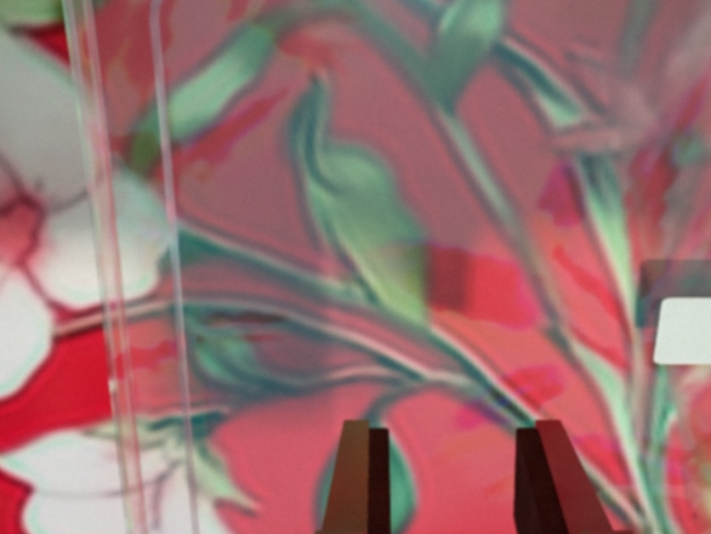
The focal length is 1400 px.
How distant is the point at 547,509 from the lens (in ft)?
0.587

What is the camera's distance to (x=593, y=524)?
17.3cm

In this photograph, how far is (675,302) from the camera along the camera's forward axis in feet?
0.800

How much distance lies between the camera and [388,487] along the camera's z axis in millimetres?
186

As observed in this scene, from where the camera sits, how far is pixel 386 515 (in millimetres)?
177

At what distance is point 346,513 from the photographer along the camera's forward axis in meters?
0.177
